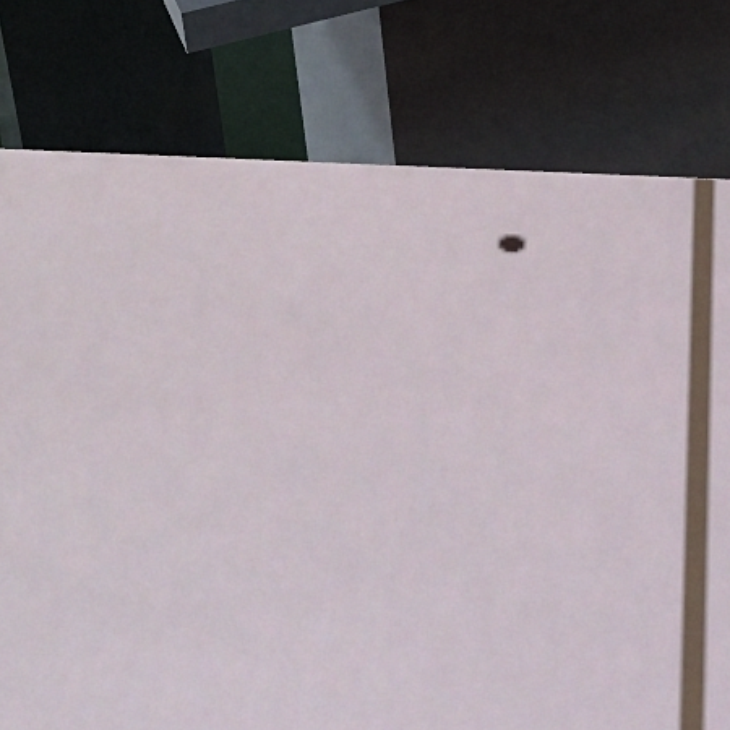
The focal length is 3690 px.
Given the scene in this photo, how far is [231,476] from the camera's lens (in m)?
0.769

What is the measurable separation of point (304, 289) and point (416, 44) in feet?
0.573

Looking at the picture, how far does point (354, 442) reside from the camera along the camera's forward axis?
0.776m

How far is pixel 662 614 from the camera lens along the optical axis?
0.737 m

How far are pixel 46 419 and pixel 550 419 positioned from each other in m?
0.107

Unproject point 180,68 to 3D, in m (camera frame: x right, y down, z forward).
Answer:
(-0.107, -0.172, 2.145)

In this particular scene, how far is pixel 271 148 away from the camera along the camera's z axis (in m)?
2.390

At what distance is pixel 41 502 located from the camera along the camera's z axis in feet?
2.506

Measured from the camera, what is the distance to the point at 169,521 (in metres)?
0.759

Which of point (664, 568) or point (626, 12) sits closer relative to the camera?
point (664, 568)

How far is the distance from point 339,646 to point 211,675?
0.026 meters

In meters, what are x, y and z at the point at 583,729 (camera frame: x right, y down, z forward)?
(0.042, 0.071, 0.715)

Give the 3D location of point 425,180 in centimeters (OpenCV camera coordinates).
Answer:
(1.4, -4.2, 84.0)

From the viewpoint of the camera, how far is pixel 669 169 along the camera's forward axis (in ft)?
3.359

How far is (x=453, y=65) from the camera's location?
0.979m

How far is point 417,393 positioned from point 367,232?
5.5 centimetres

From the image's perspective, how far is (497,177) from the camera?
2.759 feet

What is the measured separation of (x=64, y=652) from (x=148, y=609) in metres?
0.020

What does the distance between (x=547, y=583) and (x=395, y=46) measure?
261 millimetres
